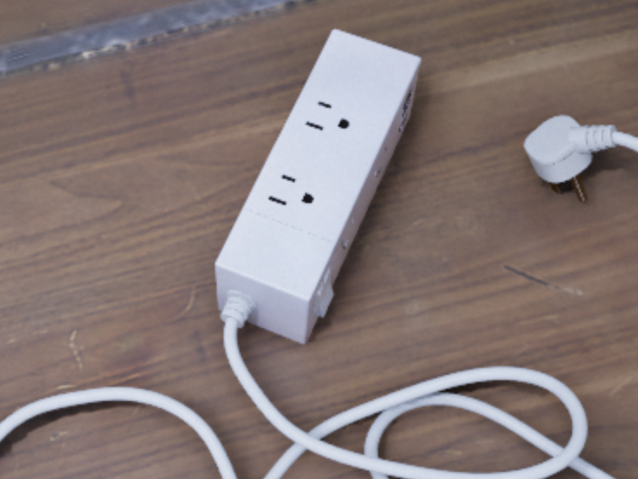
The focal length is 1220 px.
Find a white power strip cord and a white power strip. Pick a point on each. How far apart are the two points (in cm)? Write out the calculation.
White power strip cord: pixel (404, 398), depth ≈ 54.1 cm
White power strip: pixel (290, 255), depth ≈ 53.8 cm
Difference across the image ≈ 8.1 cm
Depth difference = 54.1 − 53.8 = 0.3 cm
Distance = √(difference across the image² + depth difference²) = √(8.1² + 0.3²) = 8.1 cm
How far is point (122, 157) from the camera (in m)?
0.624
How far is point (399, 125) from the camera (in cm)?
59.8
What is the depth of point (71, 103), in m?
0.640
